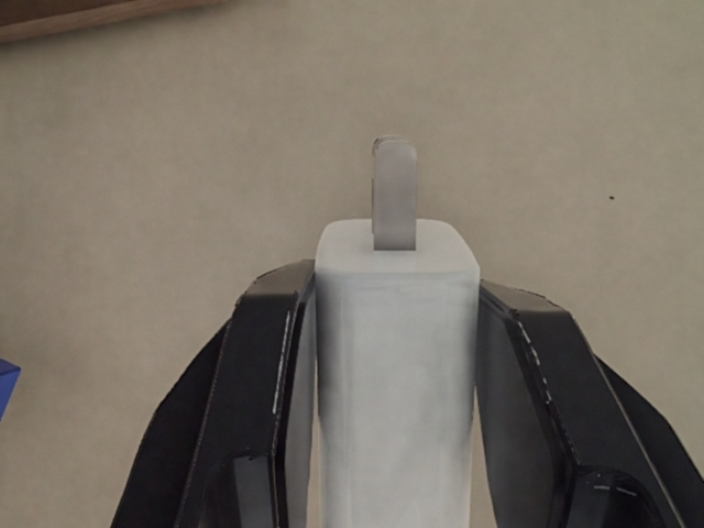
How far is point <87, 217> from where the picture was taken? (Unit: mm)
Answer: Somewhere near 175 mm.
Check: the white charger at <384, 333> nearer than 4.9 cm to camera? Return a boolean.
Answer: False
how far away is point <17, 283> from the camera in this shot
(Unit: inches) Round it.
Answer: 7 in, roughly.
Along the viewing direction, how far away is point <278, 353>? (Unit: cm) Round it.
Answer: Maybe 7 cm.
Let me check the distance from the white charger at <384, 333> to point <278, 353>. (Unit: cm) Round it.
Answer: 2 cm or so.
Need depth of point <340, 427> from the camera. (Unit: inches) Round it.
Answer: It's about 4 in away.
